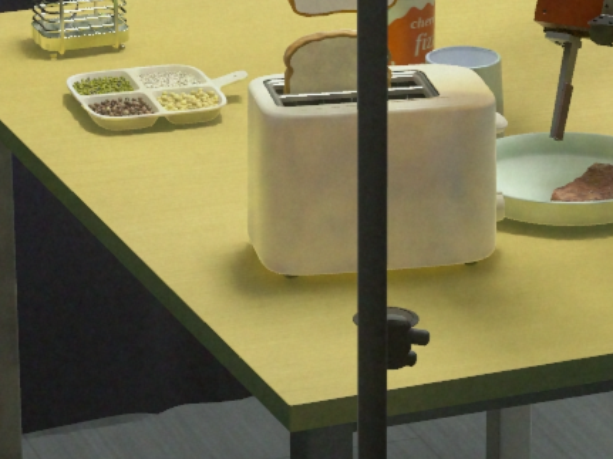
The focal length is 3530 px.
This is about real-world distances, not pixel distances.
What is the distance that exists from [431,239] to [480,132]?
107 millimetres

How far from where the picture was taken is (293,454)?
120.44 inches

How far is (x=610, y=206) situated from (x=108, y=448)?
1.54 m

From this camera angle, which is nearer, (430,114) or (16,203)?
(430,114)

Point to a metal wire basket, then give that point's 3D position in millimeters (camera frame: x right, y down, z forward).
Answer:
(49, 30), at (-281, -217, 3842)

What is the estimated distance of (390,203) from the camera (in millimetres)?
3189

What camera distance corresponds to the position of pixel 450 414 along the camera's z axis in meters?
3.08

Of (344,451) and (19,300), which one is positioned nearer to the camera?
(344,451)

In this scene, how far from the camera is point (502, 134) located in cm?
354.8

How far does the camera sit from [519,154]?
137.59 inches

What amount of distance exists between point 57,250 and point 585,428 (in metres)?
0.75

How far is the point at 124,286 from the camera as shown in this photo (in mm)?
4730

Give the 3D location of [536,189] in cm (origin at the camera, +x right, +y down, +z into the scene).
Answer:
(22.3, -3.9, 342.8)

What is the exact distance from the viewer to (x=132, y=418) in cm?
481.5

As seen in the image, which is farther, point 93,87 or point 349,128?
point 93,87

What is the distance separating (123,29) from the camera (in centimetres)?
389.8

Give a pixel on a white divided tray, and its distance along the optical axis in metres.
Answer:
(142, 121), 3.612 metres

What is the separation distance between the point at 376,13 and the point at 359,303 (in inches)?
8.79

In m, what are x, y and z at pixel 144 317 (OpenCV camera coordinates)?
(-0.219, 0.119, 4.760)
